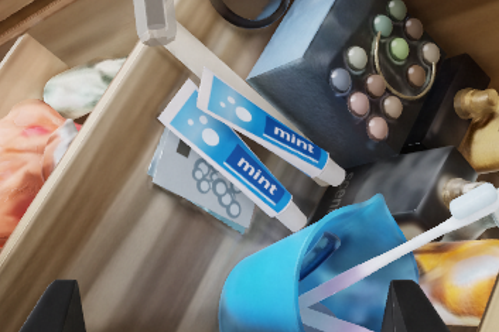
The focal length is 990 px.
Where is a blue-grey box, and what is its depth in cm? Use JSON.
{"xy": [335, 74], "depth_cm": 65.8}
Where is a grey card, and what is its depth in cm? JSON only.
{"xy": [211, 194], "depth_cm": 66.8}
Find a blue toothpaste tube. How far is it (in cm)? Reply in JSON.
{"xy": [255, 120], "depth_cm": 67.6}
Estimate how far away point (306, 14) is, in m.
0.70
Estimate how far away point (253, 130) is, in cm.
67.1
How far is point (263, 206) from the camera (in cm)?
67.9
